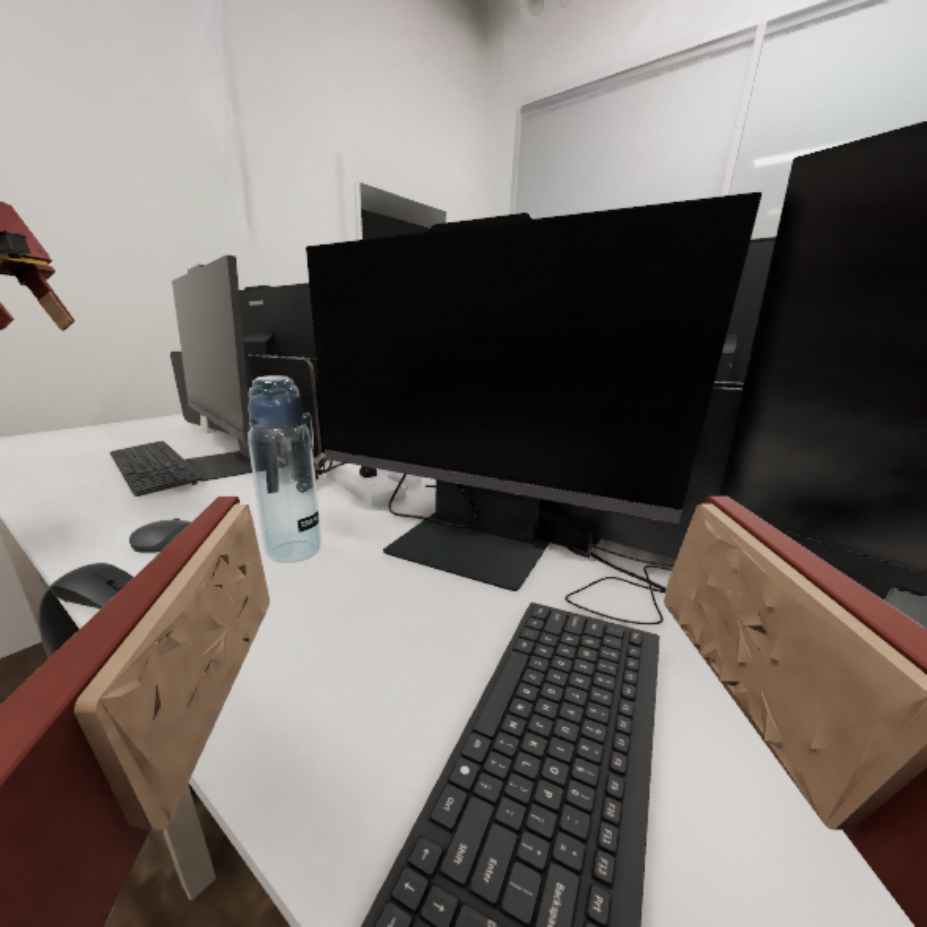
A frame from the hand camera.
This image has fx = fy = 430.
Could you estimate how far the dark grey keyboard @ [539, 833] is from the fingertips of the gripper? Tell me briefly.
Around 293 mm, I'd say.
how far sideways is point [505, 839] from the tool tip
Tell me briefly.
Looks like 45 mm right.
gripper-frame offset to point [401, 623]? Tell me briefly.
Travel 34 mm left, 320 mm down and 313 mm forward.
How far in front of the tool tip does point [505, 839] sit along the tool axis, ignoring sideways offset? Tell me briefly.
It's 75 mm.
